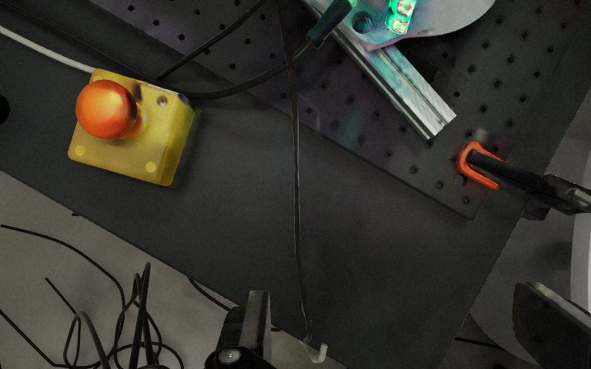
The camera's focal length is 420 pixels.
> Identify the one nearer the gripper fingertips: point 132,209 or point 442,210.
point 442,210
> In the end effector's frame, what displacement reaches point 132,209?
6.7 inches left, 0.8 inches down, 8.1 inches forward
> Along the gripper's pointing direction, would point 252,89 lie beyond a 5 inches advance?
yes
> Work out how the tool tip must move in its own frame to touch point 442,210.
3.8 inches right, 0.8 inches down, 8.0 inches forward
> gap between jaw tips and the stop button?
8.3 inches
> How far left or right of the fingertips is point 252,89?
2.6 inches left
